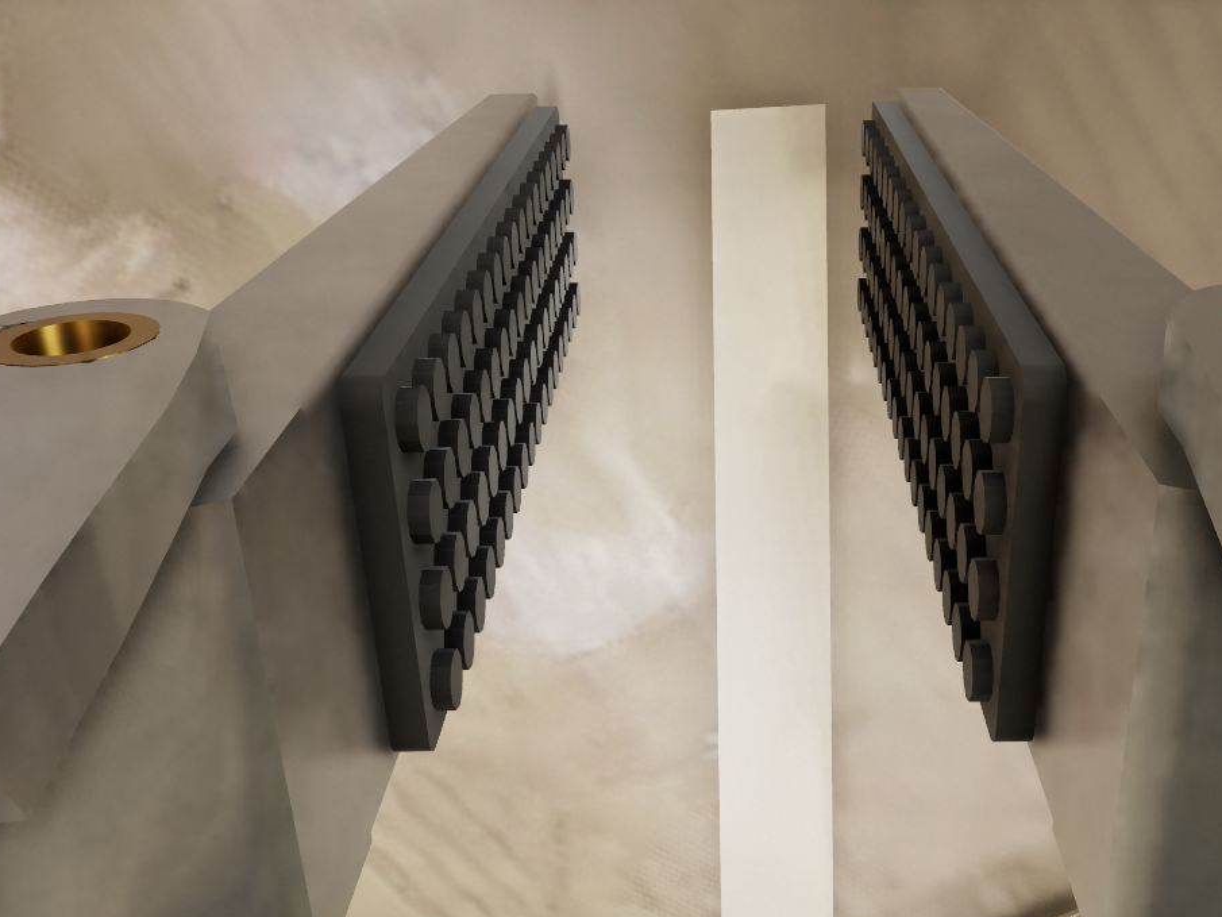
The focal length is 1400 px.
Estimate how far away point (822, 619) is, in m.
0.199
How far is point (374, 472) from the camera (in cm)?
6.4
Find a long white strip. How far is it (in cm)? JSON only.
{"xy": [774, 286], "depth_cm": 17.9}
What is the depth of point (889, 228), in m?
0.109
